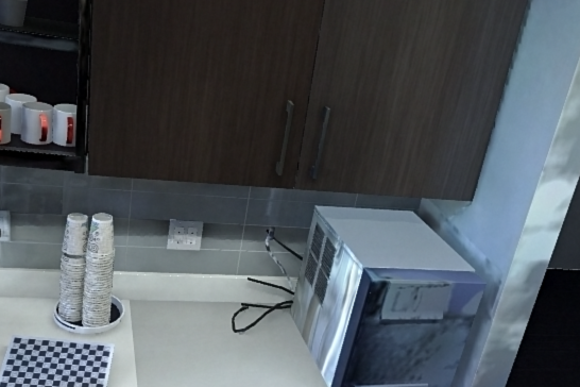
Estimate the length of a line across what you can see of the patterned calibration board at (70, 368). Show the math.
Physical size ≈ 30.0 cm
Endpoints: (3, 363), (109, 372)
Size in the image = √((109 − 3)² + (372 − 363)²) = 106 px
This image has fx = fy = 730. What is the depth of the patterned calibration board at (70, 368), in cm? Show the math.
Distance from the camera = focal length × physical size ÷ size in the image = 730 × 30.0 ÷ 106 = 206.6 cm
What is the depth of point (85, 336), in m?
2.372
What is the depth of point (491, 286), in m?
2.284
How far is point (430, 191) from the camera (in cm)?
235.3
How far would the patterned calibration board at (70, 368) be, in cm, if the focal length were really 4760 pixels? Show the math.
Distance from the camera = focal length × physical size ÷ size in the image = 4760 × 30.0 ÷ 106 = 1347.2 cm
